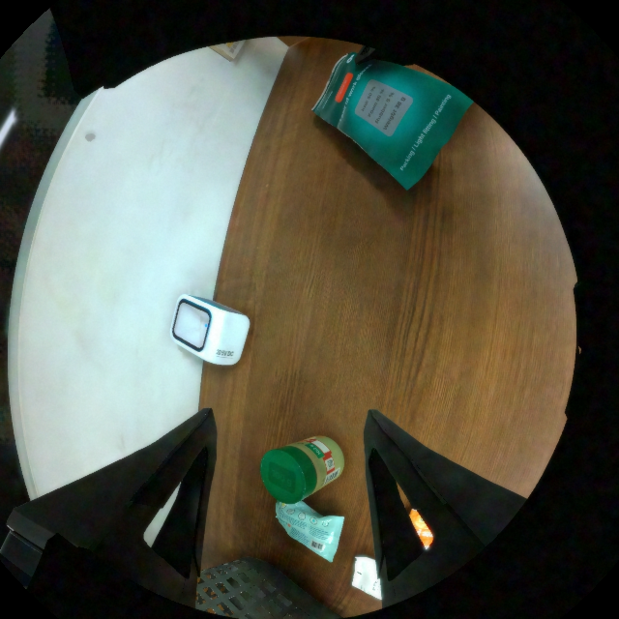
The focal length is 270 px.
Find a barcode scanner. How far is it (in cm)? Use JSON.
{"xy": [196, 326], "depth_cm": 46.4}
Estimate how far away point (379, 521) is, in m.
0.068
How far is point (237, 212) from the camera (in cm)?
52.5
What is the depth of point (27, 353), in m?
0.255
